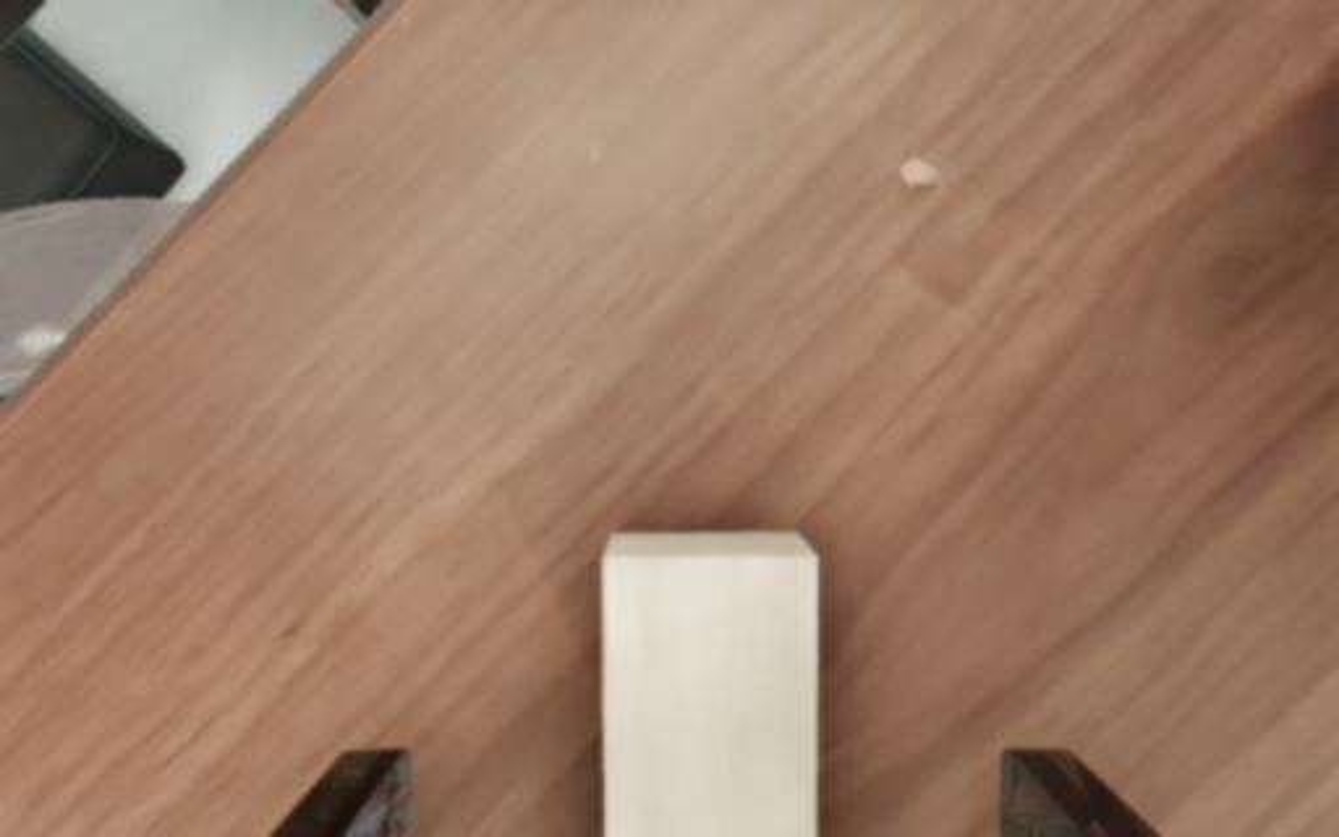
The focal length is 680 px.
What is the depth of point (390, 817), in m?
0.072
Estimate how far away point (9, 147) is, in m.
0.692
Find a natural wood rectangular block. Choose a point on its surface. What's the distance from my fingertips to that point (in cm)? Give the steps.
Where the fingertips would meet: at (699, 791), depth ≈ 8.5 cm
Natural wood rectangular block: at (670, 723), depth ≈ 9.1 cm
Forward = object depth − fingertip depth = 9.1 − 8.5 = 0.6 cm
Right of the fingertips ≈ -0.4 cm
Down from the fingertips ≈ -0.6 cm
Distance = √(forward² + right² + down²) = √(0.6² + (-0.4)² + (-0.6)²) = 0.9 cm
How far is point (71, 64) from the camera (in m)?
0.817
